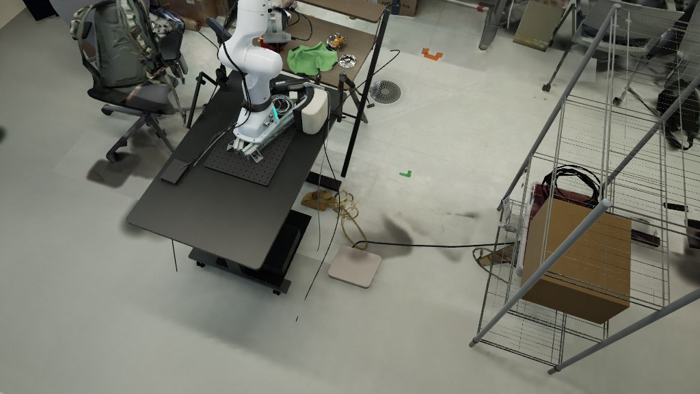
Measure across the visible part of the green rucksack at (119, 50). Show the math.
Real size: about 40.8 cm
Opposite edges: (83, 65), (155, 37)
Size in the image = sqrt((155 - 83)^2 + (65 - 37)^2) = 77 px
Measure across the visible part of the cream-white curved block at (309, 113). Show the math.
Real size: about 21.6 cm
Opposite edges: (302, 130), (321, 86)
Size in the image = sqrt((321 - 302)^2 + (130 - 86)^2) = 48 px
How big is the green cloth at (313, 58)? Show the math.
Real size: about 26.4 cm
Opposite edges: (287, 63), (336, 55)
Size in the image = sqrt((336 - 287)^2 + (63 - 55)^2) = 50 px
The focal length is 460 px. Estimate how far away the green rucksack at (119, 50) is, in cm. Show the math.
Distance from the camera = focal length * real size / size in the image = 460 * 40.8 / 77 = 243.7 cm
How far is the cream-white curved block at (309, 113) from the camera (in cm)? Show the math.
Distance from the camera = focal length * real size / size in the image = 460 * 21.6 / 48 = 207.0 cm
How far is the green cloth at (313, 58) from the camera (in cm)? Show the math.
Distance from the camera = focal length * real size / size in the image = 460 * 26.4 / 50 = 242.9 cm
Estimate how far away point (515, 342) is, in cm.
236.3
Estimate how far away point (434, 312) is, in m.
2.438
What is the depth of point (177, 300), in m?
2.441
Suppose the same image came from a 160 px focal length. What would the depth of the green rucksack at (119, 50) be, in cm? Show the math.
Distance from the camera = focal length * real size / size in the image = 160 * 40.8 / 77 = 84.8 cm
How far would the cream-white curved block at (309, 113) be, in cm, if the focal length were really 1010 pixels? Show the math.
Distance from the camera = focal length * real size / size in the image = 1010 * 21.6 / 48 = 454.5 cm
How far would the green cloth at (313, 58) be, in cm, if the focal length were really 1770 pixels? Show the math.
Distance from the camera = focal length * real size / size in the image = 1770 * 26.4 / 50 = 934.6 cm
